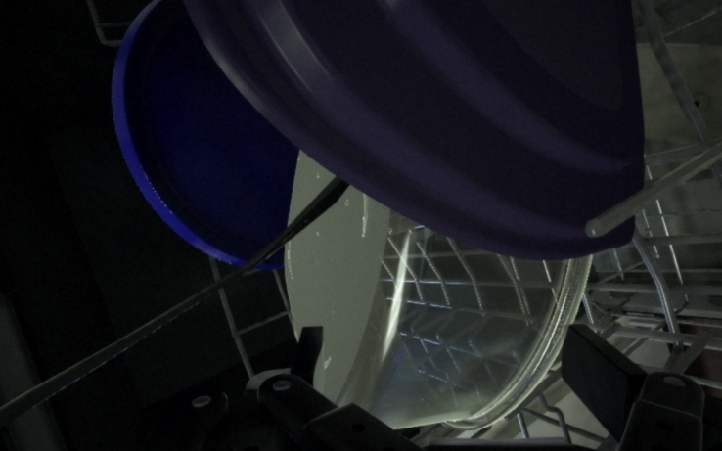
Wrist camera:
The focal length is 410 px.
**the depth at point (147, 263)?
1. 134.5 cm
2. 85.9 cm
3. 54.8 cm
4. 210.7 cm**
2

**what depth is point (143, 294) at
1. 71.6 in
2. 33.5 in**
2

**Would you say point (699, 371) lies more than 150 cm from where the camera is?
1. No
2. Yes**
1

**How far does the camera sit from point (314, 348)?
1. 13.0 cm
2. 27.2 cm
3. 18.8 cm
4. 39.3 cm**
1

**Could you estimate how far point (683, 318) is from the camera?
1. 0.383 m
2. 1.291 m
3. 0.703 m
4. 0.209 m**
3

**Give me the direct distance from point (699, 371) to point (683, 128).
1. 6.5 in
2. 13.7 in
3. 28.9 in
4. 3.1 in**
3

